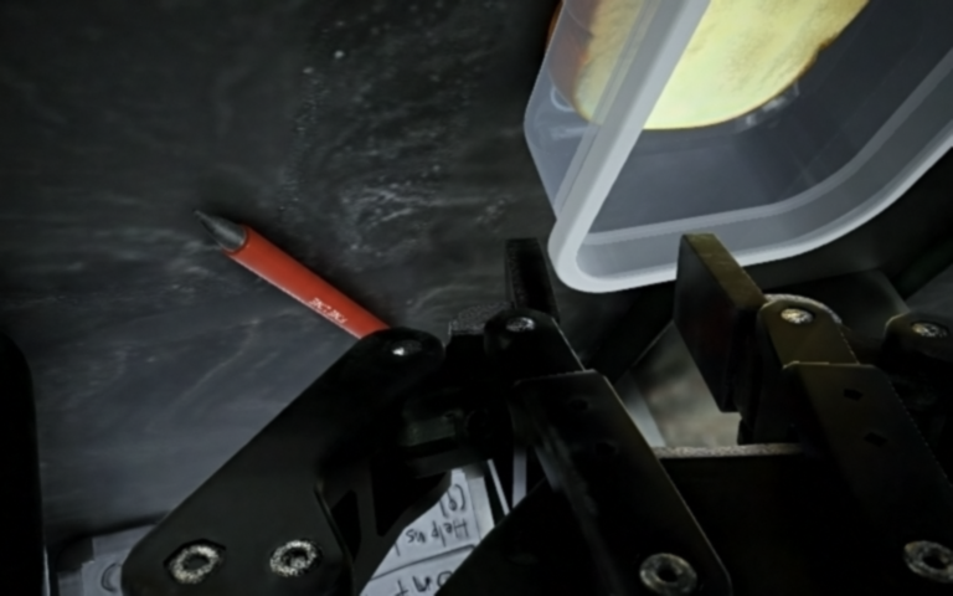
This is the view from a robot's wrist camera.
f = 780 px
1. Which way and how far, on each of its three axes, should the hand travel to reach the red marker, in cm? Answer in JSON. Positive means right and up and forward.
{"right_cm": -8.3, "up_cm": -7.1, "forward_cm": 12.7}
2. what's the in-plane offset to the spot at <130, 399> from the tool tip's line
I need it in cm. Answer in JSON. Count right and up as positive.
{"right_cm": -18.0, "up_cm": -12.5}
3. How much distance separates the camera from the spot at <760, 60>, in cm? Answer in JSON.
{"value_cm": 25.3}
